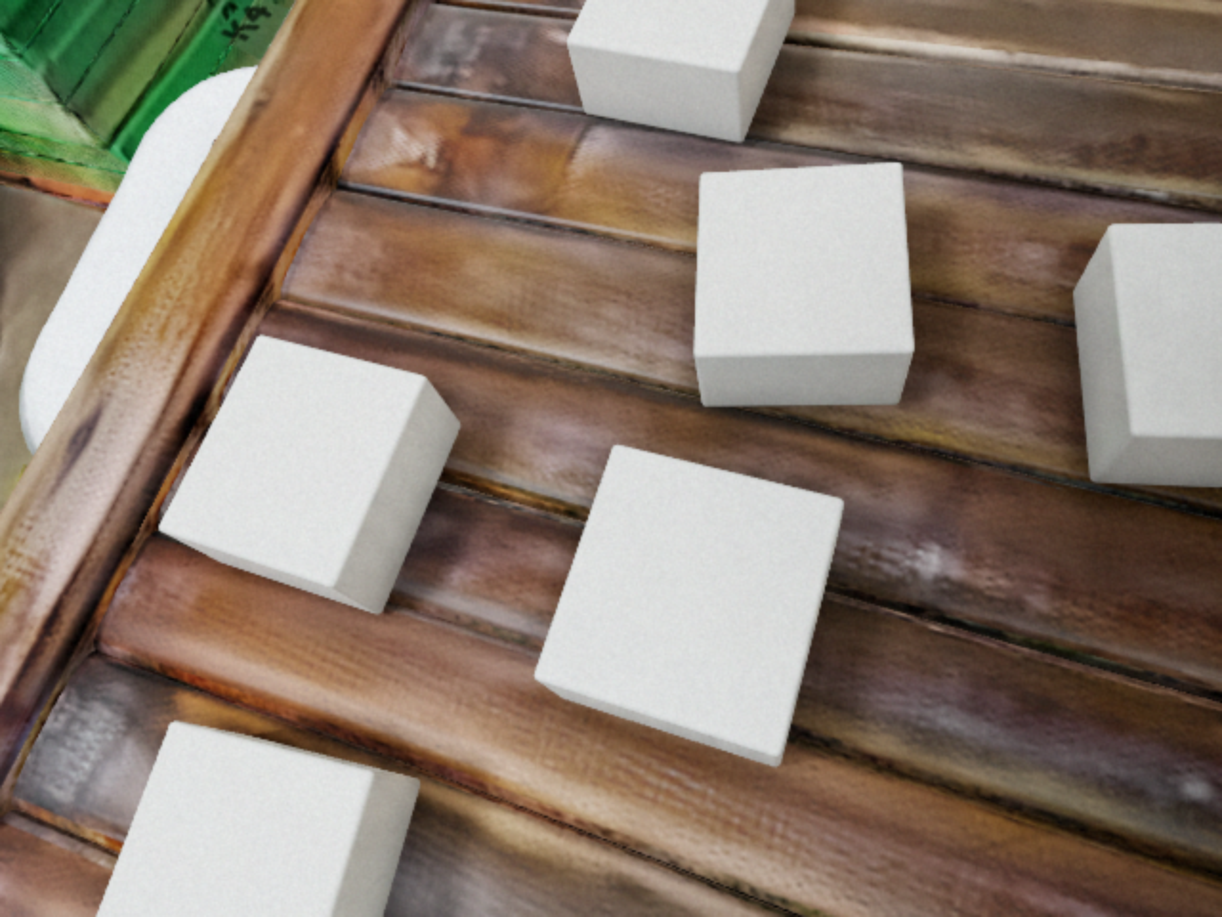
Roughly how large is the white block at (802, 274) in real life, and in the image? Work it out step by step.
Actual span: about 5.3 cm
Edge pixels: (801, 168), (804, 404)
Span in the image = sqrt((804 - 801)^2 + (404 - 168)^2) = 236 px
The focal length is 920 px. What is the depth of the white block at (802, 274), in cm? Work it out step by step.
Depth = focal length * actual span / span in the image = 920 * 5.3 / 236 = 20.7 cm
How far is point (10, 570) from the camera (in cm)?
22.2
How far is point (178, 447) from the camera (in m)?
0.232
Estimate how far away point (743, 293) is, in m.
0.197
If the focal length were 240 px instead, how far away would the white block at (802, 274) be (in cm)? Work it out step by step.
Depth = focal length * actual span / span in the image = 240 * 5.3 / 236 = 5.4 cm
